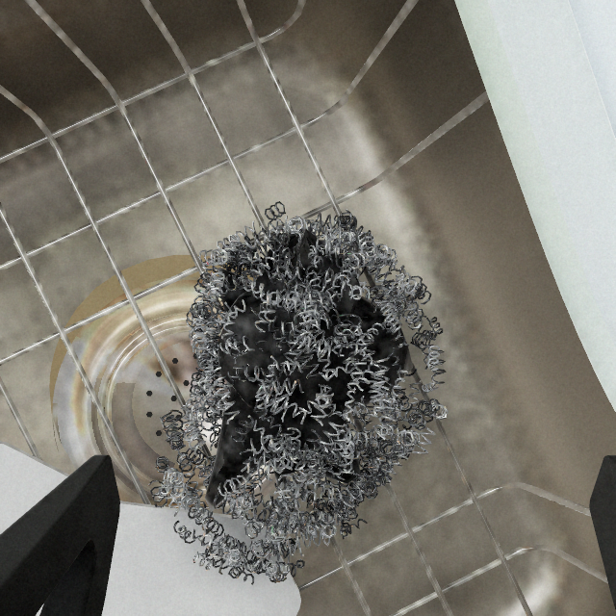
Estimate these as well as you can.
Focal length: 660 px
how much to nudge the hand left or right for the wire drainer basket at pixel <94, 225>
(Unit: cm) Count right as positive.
-7.7

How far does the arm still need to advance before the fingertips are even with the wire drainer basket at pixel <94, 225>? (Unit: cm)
10.4

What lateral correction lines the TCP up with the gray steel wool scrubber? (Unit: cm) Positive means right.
-1.0

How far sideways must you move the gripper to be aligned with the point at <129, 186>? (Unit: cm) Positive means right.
-8.1

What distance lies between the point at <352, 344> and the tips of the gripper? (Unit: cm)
6.4

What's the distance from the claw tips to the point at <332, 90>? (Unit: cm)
18.6

